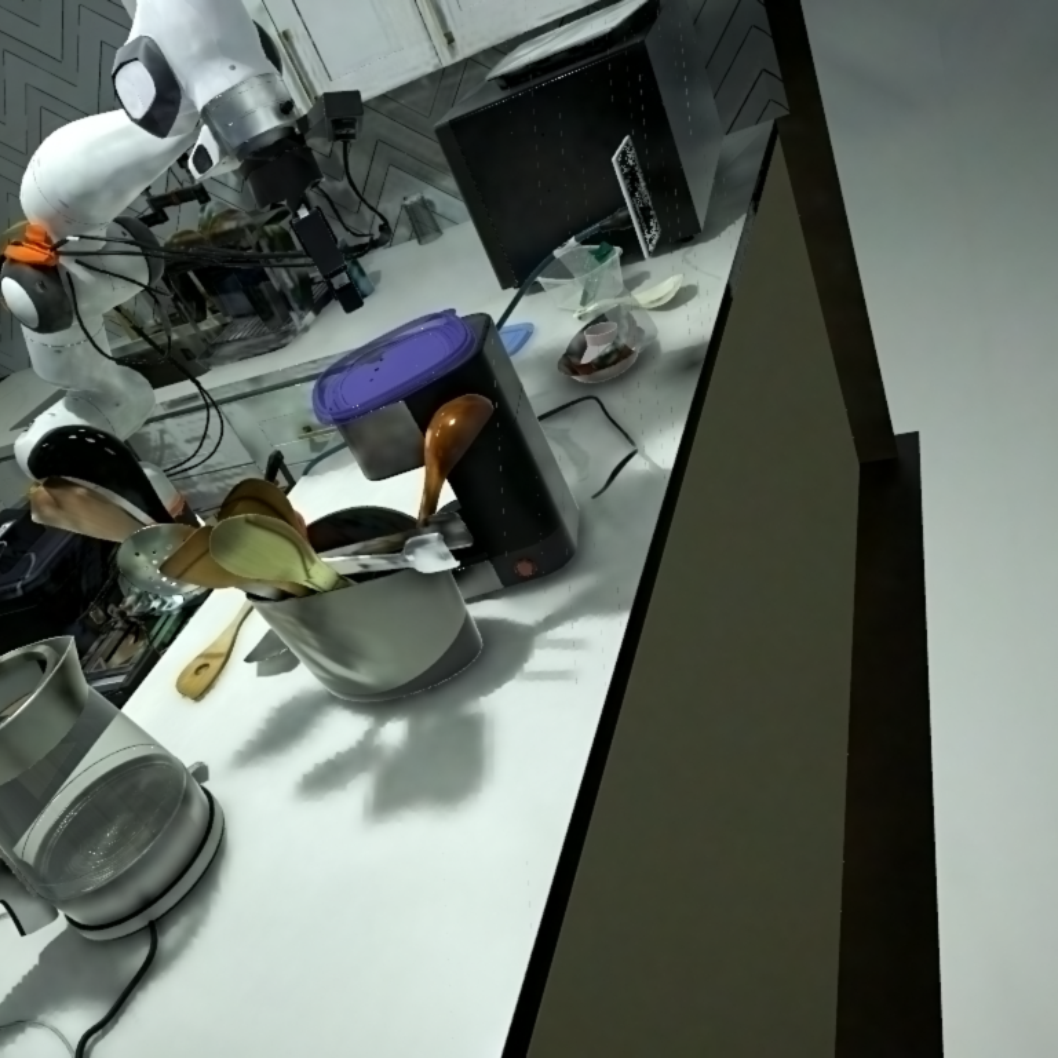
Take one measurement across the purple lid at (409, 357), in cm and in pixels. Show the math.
Physical span ~ 16.8 cm
Opposite edges: (314, 408), (469, 325)
Apparent span = sqrt((469 - 314)**2 + (408 - 325)**2) = 176 px
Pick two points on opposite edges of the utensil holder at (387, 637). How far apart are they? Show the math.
Physical span ~ 17.9 cm
Opposite edges: (293, 651), (470, 616)
Apparent span = sqrt((470 - 293)**2 + (651 - 616)**2) = 180 px
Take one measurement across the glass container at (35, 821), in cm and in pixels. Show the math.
Physical span ~ 26.4 cm
Opposite edges: (21, 936), (59, 636)
Apparent span = sqrt((59 - 21)**2 + (936 - 636)**2) = 302 px
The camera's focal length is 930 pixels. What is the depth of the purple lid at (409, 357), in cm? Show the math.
Distance = focal length * physical span / apparent span = 930 * 16.8 / 176 = 88.8 cm
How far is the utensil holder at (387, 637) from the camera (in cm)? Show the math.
Distance = focal length * physical span / apparent span = 930 * 17.9 / 180 = 92.5 cm
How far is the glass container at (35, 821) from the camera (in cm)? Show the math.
Distance = focal length * physical span / apparent span = 930 * 26.4 / 302 = 81.3 cm
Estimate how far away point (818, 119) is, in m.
1.953
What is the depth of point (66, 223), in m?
1.140
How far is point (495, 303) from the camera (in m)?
1.745
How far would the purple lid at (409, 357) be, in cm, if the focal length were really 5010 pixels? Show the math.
Distance = focal length * physical span / apparent span = 5010 * 16.8 / 176 = 478.2 cm
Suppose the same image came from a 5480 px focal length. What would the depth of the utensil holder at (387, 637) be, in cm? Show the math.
Distance = focal length * physical span / apparent span = 5480 * 17.9 / 180 = 545.0 cm
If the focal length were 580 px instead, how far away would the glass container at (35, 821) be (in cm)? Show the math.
Distance = focal length * physical span / apparent span = 580 * 26.4 / 302 = 50.7 cm
